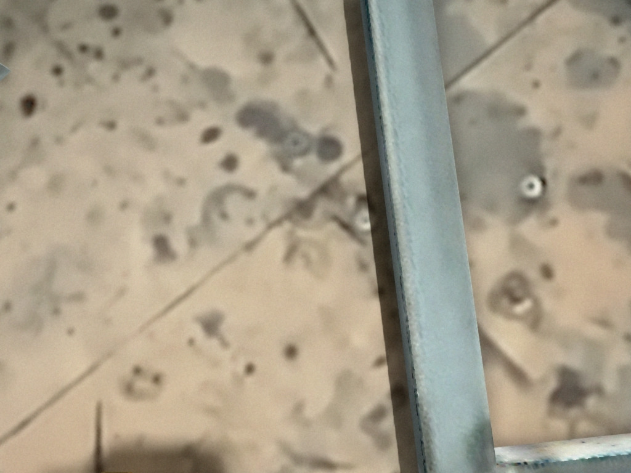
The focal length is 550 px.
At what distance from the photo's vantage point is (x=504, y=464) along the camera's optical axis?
165 millimetres

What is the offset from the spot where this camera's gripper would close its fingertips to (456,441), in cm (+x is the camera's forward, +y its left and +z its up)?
(7.5, -4.0, -1.9)

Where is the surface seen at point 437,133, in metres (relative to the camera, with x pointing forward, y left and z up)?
(0.173, -0.039, 0.033)

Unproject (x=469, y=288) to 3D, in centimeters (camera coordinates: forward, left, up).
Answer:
(16.9, -4.8, -1.6)

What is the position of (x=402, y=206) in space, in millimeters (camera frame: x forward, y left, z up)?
(171, -27, 9)

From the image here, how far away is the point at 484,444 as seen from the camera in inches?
6.46

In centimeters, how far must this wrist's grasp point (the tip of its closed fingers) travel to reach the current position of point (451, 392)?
8.6

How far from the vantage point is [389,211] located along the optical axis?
0.180m

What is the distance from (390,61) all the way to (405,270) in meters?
0.067

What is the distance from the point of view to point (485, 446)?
0.164 meters

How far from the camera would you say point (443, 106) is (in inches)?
6.85

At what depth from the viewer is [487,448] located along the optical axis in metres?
0.164

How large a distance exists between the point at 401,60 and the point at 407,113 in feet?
0.057

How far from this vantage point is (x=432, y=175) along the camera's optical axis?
172 mm

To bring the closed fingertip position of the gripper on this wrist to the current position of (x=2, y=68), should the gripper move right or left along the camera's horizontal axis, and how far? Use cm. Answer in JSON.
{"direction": "left", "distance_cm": 11.3}

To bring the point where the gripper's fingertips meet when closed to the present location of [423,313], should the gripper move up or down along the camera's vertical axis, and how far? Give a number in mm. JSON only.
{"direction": "up", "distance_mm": 19}

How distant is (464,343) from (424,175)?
5.3cm

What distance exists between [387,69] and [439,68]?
17mm

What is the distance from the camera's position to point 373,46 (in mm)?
177

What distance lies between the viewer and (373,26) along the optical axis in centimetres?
17.7

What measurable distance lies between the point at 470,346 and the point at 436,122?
0.070 metres
